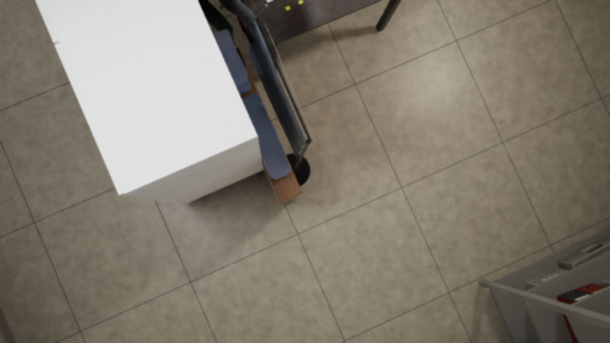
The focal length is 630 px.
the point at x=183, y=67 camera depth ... 1.89 m
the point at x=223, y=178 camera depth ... 2.75 m
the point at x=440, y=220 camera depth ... 3.31 m
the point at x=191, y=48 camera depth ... 1.90 m
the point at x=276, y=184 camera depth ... 2.72 m
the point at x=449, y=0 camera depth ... 3.39 m
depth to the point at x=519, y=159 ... 3.35 m
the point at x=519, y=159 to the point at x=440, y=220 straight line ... 0.54 m
